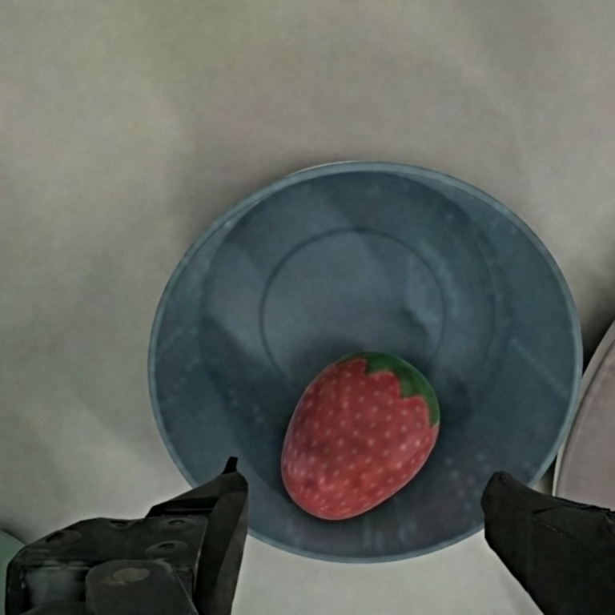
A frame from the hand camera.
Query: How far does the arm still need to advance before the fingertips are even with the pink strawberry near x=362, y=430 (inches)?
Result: 0.9
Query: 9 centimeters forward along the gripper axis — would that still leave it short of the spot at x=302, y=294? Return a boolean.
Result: false
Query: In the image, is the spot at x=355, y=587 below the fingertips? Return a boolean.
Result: true
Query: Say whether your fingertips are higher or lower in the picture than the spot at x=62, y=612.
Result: higher
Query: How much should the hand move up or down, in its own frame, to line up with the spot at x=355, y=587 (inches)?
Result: down 2.5
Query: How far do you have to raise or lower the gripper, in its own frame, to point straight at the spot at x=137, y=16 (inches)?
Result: up 5.3
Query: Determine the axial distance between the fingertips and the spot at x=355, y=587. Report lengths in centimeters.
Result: 9.6
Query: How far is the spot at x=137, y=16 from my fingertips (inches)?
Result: 6.0
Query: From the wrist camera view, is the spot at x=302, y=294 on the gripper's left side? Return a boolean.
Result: true
